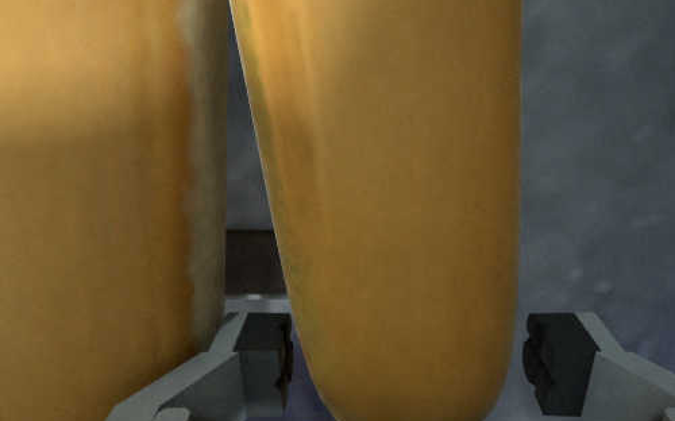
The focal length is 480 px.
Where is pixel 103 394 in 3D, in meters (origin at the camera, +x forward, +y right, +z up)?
(0.091, -0.043, -0.034)

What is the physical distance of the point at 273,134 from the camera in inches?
3.04

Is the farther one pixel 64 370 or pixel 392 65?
pixel 64 370

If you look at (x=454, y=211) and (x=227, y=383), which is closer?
(x=454, y=211)

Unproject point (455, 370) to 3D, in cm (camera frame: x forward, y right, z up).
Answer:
(8.6, 2.2, -2.9)

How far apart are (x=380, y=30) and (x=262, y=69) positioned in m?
0.019

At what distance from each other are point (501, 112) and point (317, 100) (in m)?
0.028

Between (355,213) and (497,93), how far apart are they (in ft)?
0.093

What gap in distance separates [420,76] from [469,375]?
55 mm

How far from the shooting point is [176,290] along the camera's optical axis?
0.092 m

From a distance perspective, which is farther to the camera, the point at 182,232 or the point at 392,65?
the point at 182,232

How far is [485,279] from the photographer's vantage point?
8.1cm

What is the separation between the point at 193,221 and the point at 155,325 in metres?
0.020

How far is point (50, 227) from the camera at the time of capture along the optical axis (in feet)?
0.259

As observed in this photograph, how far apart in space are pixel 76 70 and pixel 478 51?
57 mm

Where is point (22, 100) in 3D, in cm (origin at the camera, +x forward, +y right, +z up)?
(7.2, -4.5, 1.6)

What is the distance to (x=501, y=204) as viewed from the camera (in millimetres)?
78

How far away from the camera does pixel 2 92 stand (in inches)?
2.82

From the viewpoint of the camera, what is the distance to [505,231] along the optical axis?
0.264 feet

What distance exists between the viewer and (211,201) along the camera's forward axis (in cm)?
9.8

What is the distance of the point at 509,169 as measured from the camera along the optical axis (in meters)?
0.078
